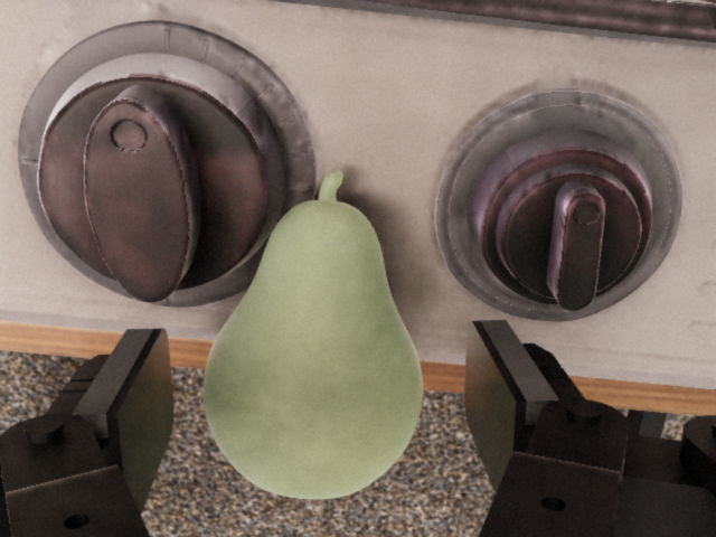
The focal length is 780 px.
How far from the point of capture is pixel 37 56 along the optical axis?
15.0 centimetres

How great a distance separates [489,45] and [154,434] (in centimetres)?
9.4

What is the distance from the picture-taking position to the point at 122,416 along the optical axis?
11.7 centimetres

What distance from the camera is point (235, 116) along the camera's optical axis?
5.61 inches

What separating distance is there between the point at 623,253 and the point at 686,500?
56mm

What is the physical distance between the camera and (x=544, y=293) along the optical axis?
151mm

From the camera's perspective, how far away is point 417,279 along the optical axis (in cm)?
16.7

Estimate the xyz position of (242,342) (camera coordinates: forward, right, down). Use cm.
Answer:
(13.9, -2.0, 1.3)

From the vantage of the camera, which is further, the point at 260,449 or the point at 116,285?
the point at 116,285

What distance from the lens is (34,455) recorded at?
0.333 feet

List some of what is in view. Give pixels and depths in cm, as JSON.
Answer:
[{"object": "green pear", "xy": [291, 410], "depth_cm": 13.2}, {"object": "knob", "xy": [570, 212], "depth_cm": 13.7}]

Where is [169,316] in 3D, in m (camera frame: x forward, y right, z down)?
(0.172, -0.041, 0.010)

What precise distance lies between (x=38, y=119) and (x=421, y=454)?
2.426ft

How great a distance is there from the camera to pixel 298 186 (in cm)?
15.7

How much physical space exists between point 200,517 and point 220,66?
0.819m

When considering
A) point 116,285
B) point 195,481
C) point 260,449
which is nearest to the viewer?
point 260,449

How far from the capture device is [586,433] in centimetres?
10.6

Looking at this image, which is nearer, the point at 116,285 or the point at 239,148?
the point at 239,148
